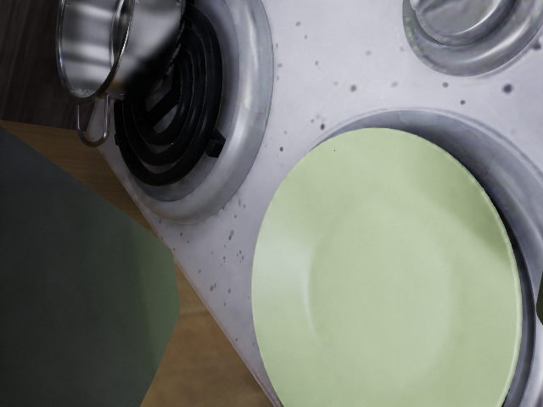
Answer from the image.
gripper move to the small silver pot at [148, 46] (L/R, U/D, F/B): 8.2 cm to the left, 0.8 cm up, 17.3 cm forward
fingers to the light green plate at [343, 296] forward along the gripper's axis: 7.6 cm
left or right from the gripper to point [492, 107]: right
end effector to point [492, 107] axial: 9.0 cm
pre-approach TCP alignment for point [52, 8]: 16.1 cm to the left, 1.5 cm up
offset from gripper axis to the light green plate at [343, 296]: 0.1 cm to the right, 5.6 cm down
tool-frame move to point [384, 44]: 1.6 cm to the right, 1.5 cm up, 12.9 cm forward
